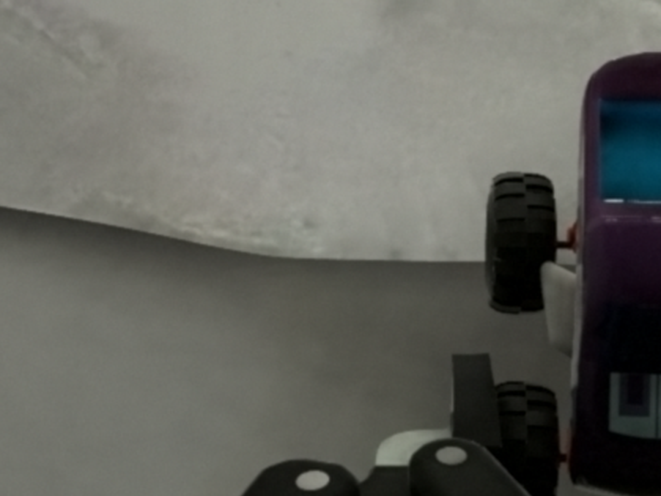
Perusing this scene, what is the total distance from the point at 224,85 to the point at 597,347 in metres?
0.142

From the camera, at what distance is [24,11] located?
268 millimetres

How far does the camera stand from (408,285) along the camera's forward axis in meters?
0.238

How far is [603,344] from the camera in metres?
0.133

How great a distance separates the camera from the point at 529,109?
0.220 meters

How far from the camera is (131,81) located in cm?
25.3

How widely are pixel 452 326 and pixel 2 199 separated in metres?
0.124

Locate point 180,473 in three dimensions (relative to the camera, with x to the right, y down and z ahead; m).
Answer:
(-0.038, 0.058, 0.233)

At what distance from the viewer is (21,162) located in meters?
0.255

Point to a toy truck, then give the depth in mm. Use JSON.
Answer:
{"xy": [650, 270], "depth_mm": 129}

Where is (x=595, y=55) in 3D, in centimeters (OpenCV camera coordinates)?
(6.8, -4.8, 22.3)

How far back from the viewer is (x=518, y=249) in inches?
6.17

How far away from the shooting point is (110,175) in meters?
0.246
